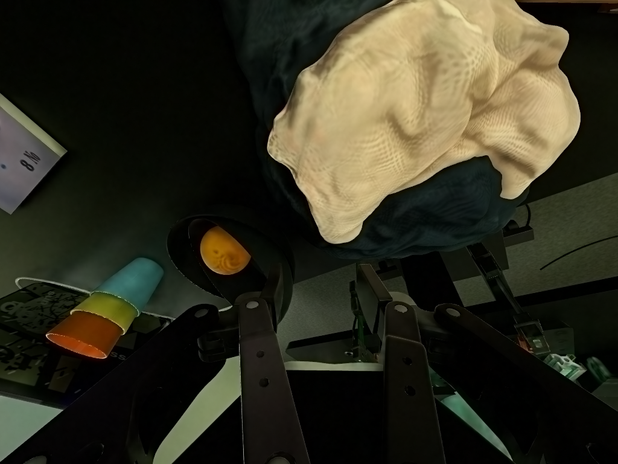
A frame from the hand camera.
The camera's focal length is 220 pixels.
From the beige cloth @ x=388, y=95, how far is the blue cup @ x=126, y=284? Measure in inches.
Straight line: 17 in.
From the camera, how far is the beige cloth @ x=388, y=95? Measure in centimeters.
About 11 cm.
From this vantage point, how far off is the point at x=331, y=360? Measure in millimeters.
Somewhere near 465 mm.
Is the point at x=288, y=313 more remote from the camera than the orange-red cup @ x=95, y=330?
yes
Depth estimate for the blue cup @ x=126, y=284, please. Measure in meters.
Roughly 0.35 m from the viewpoint.
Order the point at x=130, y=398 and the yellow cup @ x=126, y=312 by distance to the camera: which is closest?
That would be the point at x=130, y=398.
